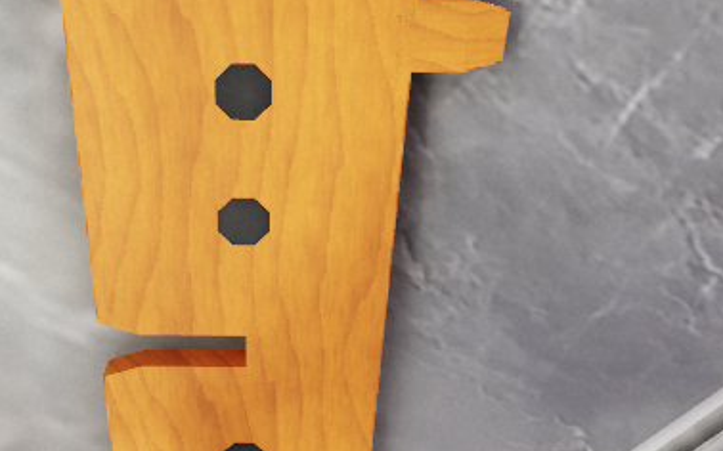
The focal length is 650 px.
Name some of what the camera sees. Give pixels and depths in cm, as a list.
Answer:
- orange divider (217, 69): 8.8 cm

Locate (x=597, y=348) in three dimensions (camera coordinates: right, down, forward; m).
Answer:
(0.041, 0.022, 0.123)

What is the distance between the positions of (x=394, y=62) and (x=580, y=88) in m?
0.030

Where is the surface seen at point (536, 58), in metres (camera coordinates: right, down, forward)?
(0.025, -0.025, 0.099)

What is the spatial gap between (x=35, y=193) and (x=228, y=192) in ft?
0.104

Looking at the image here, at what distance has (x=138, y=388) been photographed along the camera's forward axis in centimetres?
10.8

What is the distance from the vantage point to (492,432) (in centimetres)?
12.9

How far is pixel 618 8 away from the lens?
9.8 cm

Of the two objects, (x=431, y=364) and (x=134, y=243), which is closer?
(x=134, y=243)

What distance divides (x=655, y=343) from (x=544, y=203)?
3.7cm

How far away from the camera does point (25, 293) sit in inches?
4.07

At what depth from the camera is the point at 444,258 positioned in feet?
0.365

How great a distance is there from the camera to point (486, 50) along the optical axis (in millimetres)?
93

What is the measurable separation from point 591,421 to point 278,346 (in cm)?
6.4

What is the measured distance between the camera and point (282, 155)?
0.094 meters

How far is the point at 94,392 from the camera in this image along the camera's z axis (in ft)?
0.372
